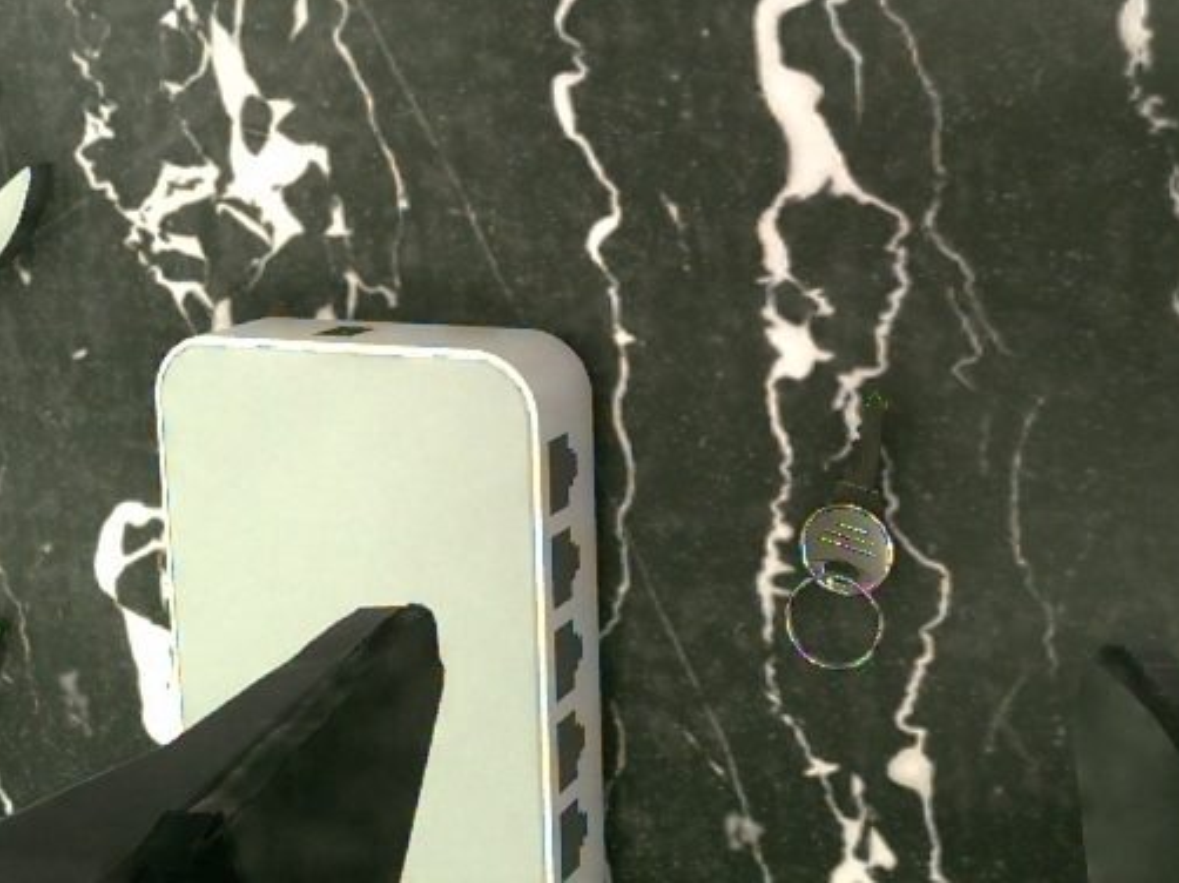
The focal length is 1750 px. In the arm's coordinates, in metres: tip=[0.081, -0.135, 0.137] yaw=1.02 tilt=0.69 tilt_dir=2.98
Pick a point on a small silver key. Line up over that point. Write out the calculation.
Small silver key: at (839, 536)
Where the gripper would land: (1035, 340)
Offset right in the picture ≈ -0.028 m
Offset up in the picture ≈ -0.033 m
Picture right, in the arm's axes = (cos(yaw), sin(yaw)) = (cos(1.02), sin(1.02)) = (0.523, 0.852)
Picture up, in the arm's axes = (-sin(yaw), cos(yaw)) = (-0.852, 0.523)
Move = offset right × picture right + offset up × picture up = -0.028 × (0.523, 0.852) + (-0.033) × (-0.852, 0.523) = (0.013, -0.041) m
Target = tip + move = (0.081, -0.135) + (0.013, -0.041) = (0.094, -0.176) m
Distance to move = √(0.013² + (-0.041)²) = 0.043 m
Lined up to begin with (within 0.02 m)? 0.043 ≥ 0.02, so no
